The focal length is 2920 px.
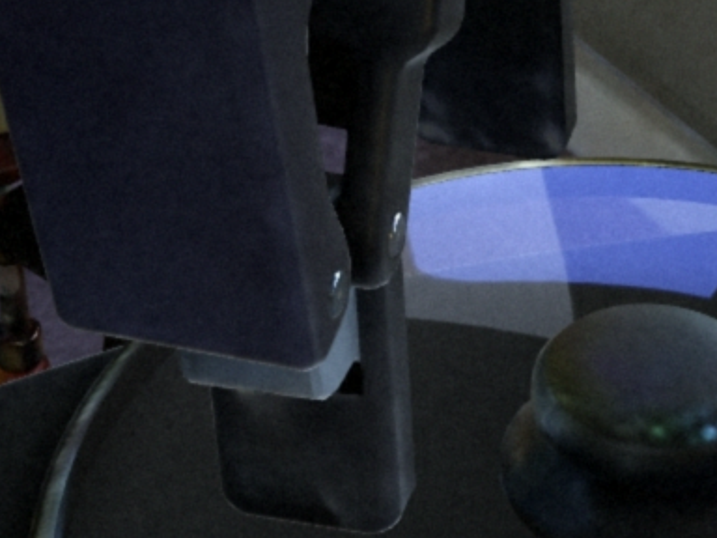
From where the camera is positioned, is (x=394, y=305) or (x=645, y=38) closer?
(x=394, y=305)

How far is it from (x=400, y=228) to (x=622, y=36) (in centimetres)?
154.9

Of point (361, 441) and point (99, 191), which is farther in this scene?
point (361, 441)

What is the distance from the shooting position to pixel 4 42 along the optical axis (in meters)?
0.262

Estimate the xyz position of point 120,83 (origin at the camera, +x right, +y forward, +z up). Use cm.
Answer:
(-2.1, 26.1, 1.7)

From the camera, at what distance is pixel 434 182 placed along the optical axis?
28.93 inches

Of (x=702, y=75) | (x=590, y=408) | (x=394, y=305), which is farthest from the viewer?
(x=702, y=75)

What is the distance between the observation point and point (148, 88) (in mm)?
260

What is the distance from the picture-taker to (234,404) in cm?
32.6

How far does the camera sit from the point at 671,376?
60.9cm

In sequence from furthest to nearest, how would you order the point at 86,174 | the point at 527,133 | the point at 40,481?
the point at 40,481, the point at 527,133, the point at 86,174

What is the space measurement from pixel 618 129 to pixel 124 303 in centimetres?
159.0

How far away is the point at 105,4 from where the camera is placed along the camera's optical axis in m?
0.254

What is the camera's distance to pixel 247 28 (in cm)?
25.1

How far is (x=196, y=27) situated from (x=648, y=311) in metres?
0.383

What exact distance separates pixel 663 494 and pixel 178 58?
14.37 inches

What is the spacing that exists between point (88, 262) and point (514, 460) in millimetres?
354

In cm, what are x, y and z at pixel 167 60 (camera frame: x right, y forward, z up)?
(-1.7, 25.7, 1.8)

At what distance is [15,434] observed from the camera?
0.682 m

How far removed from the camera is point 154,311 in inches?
11.14

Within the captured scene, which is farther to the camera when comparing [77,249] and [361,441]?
[361,441]

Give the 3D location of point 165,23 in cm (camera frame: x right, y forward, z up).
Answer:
(-1.7, 25.3, 2.1)

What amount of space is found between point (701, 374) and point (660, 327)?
0.017 metres
